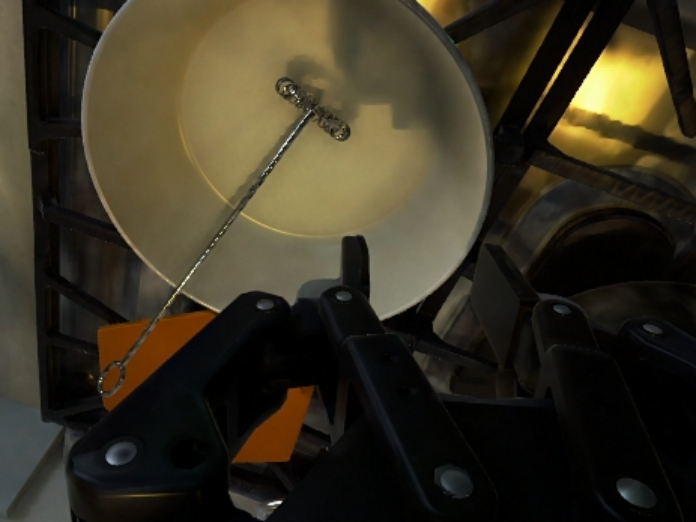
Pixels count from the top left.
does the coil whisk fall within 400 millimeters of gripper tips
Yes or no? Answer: Yes
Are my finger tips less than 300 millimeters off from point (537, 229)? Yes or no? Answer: Yes
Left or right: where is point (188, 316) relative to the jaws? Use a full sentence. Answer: Horizontally, point (188, 316) is offset from the gripper to the left.
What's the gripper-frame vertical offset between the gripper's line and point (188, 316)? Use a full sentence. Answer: The up/down offset of point (188, 316) from the tool axis, in the gripper frame, is 120 millimeters down.
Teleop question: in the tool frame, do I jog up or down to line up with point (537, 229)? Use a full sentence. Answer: In the tool frame, pointing straight at point (537, 229) requires the gripper to move down.
